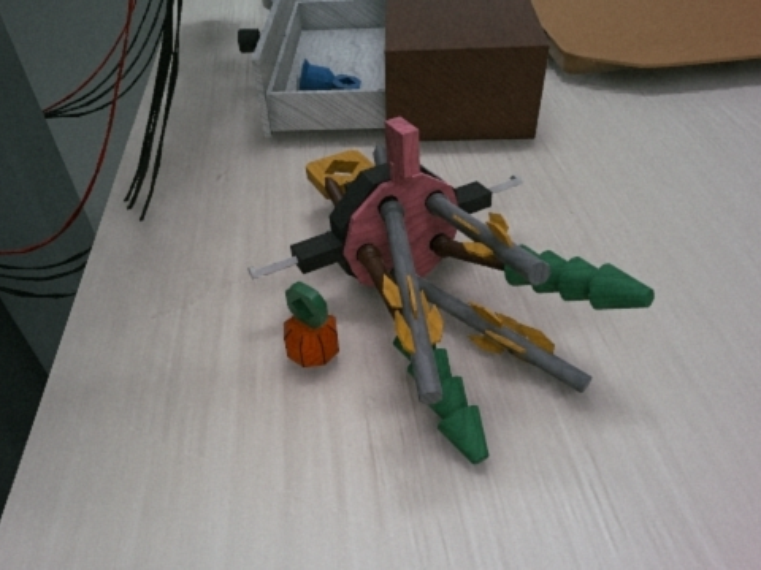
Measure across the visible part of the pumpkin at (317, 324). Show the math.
Physical size ≈ 3.0 cm
Edge pixels: (283, 324), (336, 324)
Apparent size = 336 - 283 = 53 px
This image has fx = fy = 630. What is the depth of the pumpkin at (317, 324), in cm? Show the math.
Distance from the camera = focal length * physical size / apparent size = 630 * 3.0 / 53 = 35.7 cm
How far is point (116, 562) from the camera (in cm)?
28.6
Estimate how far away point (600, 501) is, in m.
0.29
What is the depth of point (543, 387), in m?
0.34
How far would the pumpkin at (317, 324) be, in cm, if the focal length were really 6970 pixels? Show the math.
Distance from the camera = focal length * physical size / apparent size = 6970 * 3.0 / 53 = 394.5 cm
